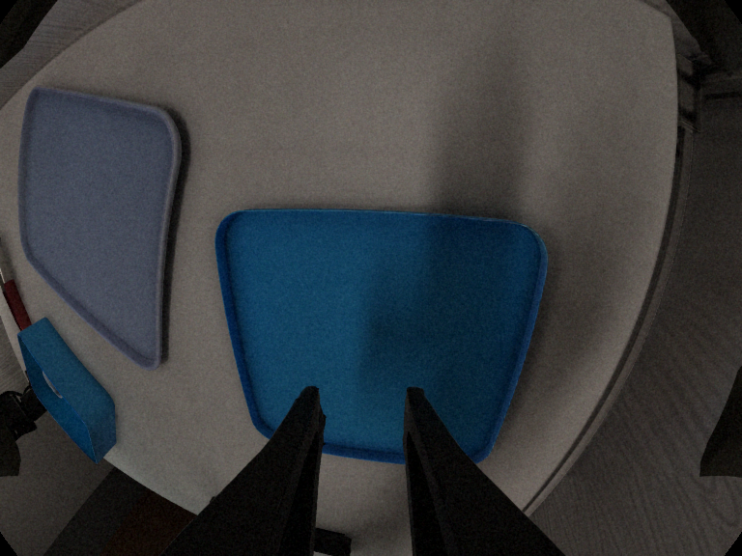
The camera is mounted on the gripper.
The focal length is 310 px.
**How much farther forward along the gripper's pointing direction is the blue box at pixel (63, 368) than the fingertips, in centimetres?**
9.8 cm

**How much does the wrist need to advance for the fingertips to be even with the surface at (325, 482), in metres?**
0.054 m

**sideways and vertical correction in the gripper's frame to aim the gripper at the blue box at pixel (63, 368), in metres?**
left by 0.398 m and down by 0.146 m

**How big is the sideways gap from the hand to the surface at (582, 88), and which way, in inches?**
right by 4.5 in

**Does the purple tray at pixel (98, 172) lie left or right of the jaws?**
left

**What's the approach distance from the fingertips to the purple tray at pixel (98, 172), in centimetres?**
13.4 cm

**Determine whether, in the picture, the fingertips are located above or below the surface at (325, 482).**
above

